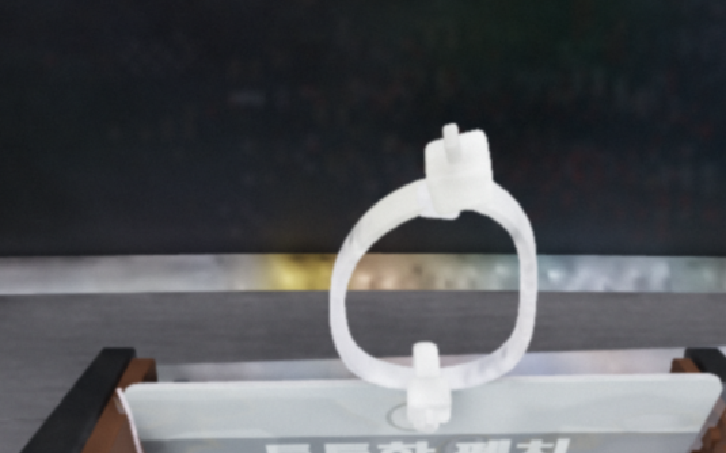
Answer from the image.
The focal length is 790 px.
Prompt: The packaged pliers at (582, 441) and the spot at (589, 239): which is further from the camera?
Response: The spot at (589, 239)

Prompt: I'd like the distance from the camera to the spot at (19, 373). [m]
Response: About 0.290 metres

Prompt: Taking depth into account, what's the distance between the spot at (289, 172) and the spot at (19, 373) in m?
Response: About 0.131 metres

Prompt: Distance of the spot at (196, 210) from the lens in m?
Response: About 0.275 metres

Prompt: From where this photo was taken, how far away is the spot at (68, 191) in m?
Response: About 0.258 metres

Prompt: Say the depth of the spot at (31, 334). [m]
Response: About 0.296 metres

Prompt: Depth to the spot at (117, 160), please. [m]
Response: About 0.240 metres

